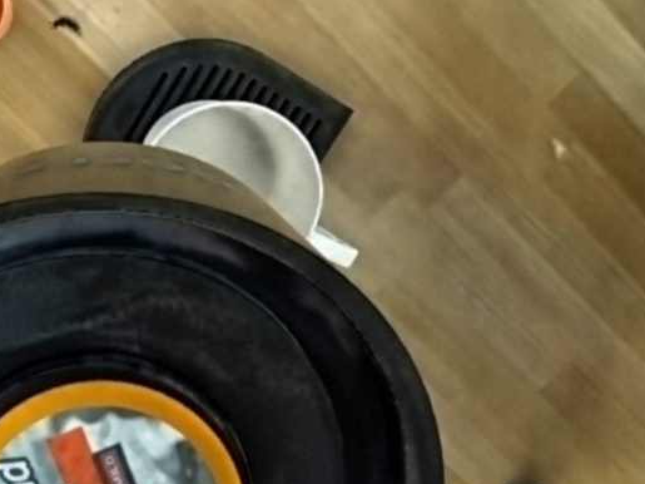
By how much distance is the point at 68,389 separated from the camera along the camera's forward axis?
0.112 metres

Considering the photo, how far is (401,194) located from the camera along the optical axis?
1.378 feet

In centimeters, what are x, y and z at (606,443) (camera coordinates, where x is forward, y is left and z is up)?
(49.1, -15.8, -11.7)

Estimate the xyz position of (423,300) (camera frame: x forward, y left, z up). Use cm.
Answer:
(43.9, -5.2, -3.2)

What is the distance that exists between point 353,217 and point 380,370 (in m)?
0.288

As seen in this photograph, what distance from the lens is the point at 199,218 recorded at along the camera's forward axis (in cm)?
11.5

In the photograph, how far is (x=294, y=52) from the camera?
15.17 inches

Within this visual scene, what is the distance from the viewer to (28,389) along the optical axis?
4.41 inches

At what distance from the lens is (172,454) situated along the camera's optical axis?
119mm

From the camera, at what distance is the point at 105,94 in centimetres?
33.5

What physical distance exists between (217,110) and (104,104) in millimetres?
55

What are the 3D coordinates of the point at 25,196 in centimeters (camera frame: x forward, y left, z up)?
(10.9, 4.7, 0.7)

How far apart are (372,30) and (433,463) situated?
297 millimetres

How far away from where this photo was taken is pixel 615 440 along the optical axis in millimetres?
492

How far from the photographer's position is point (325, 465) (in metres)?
0.133
